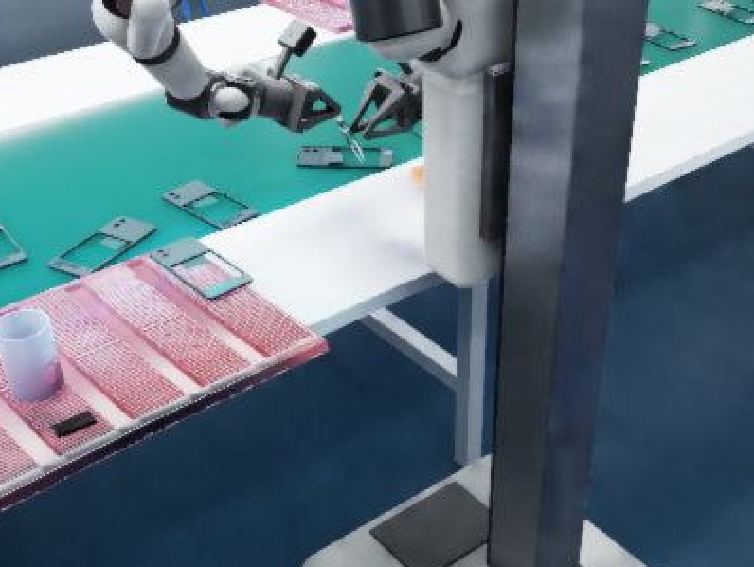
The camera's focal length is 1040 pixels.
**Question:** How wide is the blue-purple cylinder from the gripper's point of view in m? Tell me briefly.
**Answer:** About 0.06 metres.

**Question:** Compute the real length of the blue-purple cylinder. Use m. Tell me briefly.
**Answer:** Around 0.11 metres, longest side.

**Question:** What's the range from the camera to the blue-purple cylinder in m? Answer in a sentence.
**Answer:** I'd say 1.18 metres.

